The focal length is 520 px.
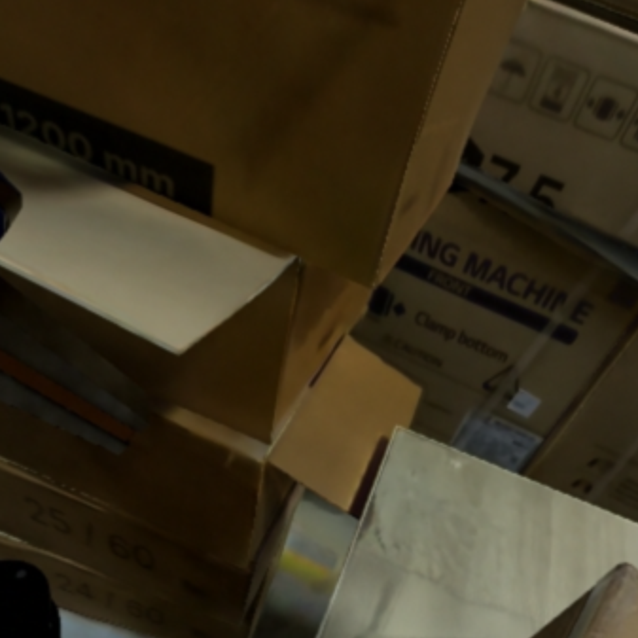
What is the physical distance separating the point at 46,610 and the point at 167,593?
198mm

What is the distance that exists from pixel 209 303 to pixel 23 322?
0.216 metres

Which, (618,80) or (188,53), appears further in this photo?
(618,80)

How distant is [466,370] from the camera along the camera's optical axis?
0.959 metres

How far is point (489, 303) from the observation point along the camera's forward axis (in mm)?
885

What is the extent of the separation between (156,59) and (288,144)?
0.356 ft

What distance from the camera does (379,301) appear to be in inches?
37.85

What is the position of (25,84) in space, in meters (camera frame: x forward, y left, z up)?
(0.479, 0.225, 0.174)

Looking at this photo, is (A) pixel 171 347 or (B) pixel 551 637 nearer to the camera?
(B) pixel 551 637

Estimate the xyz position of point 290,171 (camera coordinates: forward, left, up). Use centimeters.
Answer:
(41.5, 1.6, 10.3)

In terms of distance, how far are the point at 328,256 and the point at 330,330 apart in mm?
257

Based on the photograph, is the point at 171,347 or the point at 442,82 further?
the point at 442,82

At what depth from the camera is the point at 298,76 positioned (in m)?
0.384

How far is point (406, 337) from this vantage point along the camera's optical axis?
0.977 meters

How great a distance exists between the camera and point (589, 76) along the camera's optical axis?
693 millimetres

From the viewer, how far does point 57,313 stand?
61.1cm

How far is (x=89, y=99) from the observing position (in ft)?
1.507

